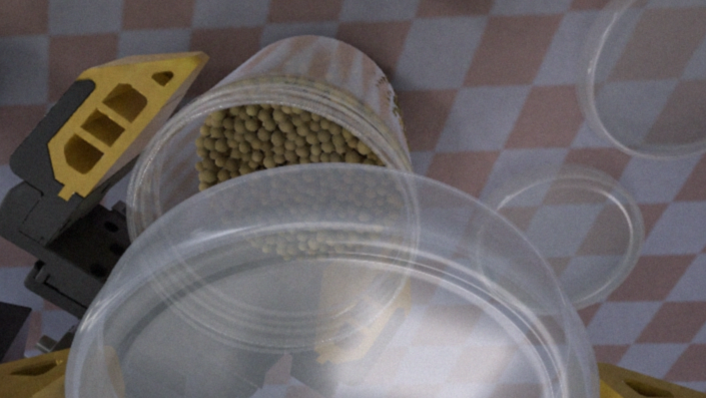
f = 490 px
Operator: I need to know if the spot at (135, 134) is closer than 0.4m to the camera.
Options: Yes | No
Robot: Yes
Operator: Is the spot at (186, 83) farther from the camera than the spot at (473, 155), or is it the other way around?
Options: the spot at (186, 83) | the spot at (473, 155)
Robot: the spot at (473, 155)
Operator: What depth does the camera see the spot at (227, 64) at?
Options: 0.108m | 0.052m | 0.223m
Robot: 0.223m
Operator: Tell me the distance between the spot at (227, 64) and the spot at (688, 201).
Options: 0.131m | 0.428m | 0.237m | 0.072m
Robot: 0.237m
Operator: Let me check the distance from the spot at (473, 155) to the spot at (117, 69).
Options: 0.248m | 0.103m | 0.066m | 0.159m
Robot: 0.159m
